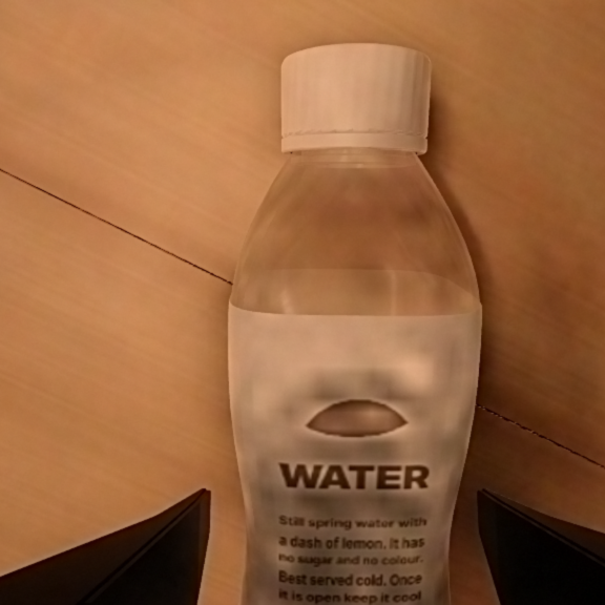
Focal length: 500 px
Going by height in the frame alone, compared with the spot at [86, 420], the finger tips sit lower.
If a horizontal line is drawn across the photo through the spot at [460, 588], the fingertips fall above it.
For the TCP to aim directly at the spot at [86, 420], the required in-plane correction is 0.083 m to the left and 0.022 m up.
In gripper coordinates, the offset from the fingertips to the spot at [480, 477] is 0.049 m to the right, 0.003 m up and 0.031 m forward.
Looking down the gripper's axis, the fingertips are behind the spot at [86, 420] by 0.024 m.
